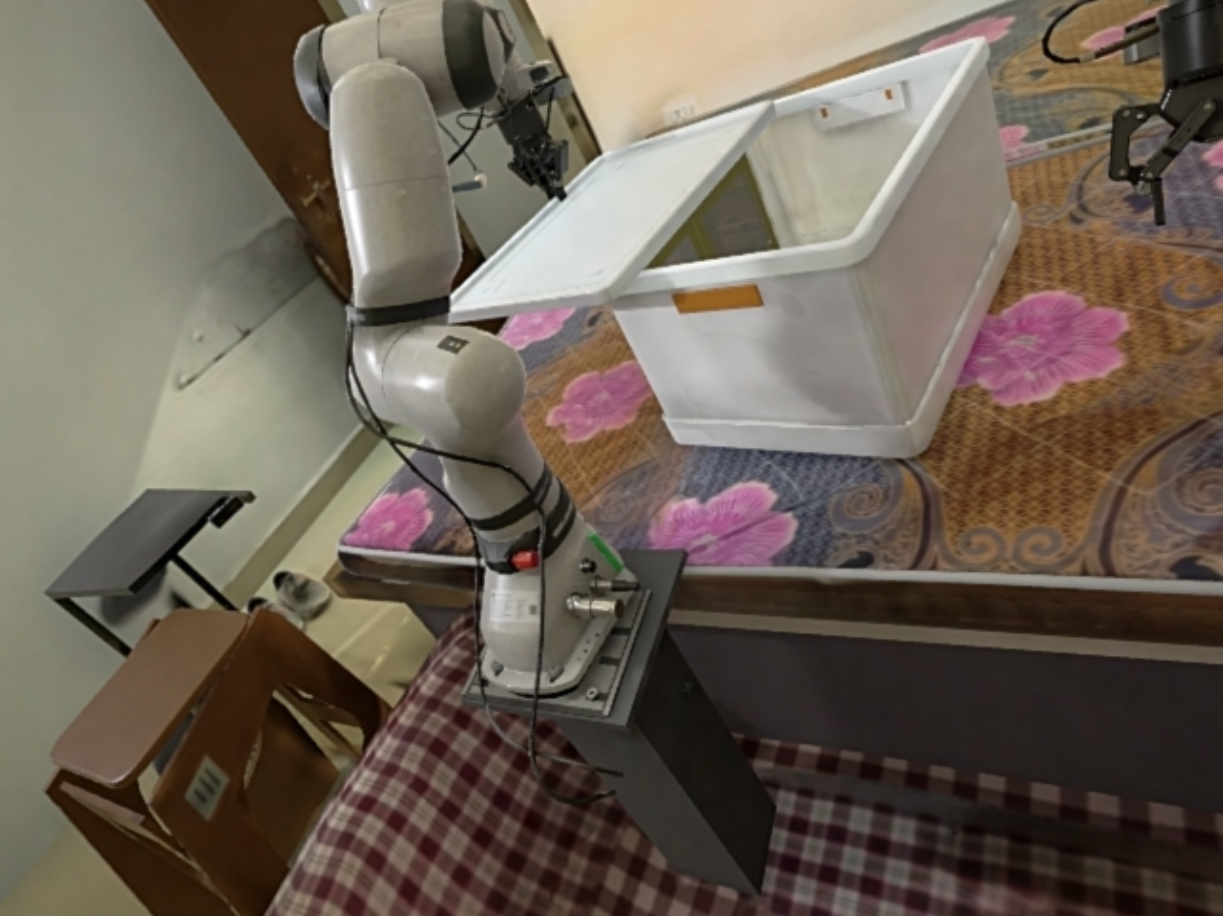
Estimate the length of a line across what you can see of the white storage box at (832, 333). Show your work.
Real size ≈ 57.7 cm
Opposite edges: (673, 435), (1018, 216)
Size in pixels = sqrt((1018 - 673)^2 + (435 - 216)^2) = 409 px
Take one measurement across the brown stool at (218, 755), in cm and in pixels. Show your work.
Real size ≈ 55.7 cm
Opposite edges: (120, 880), (311, 639)
Size in pixels = sqrt((311 - 120)^2 + (880 - 639)^2) = 308 px
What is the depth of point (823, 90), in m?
1.120
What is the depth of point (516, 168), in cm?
130.2
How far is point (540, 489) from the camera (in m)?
0.802
